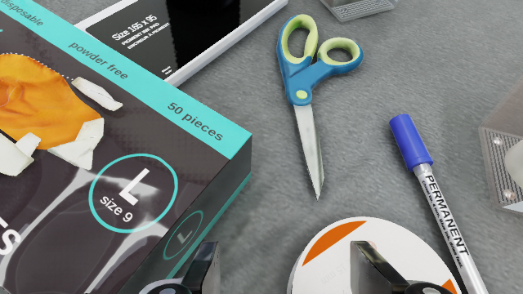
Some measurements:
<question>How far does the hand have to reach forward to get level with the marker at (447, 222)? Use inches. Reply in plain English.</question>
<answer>3.2 in ahead.</answer>
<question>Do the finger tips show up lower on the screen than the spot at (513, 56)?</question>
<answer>Yes.</answer>
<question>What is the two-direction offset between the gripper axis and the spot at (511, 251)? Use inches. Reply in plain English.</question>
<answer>The gripper should go 6.7 in right and 1.3 in down.</answer>
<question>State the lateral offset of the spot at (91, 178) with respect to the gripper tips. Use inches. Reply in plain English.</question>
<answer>3.8 in left, approximately.</answer>
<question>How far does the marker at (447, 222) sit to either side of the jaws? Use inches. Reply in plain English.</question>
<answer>Should be 4.7 in right.</answer>
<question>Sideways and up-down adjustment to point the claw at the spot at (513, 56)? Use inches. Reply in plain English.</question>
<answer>That's 10.6 in right and 5.4 in up.</answer>
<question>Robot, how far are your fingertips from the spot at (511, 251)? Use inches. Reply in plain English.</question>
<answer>Looks like 7.6 in.</answer>
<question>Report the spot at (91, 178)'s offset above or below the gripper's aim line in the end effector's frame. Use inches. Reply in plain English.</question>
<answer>Target offset 1.2 in up.</answer>
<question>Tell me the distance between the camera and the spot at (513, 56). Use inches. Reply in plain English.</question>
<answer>13.1 in from the camera.</answer>
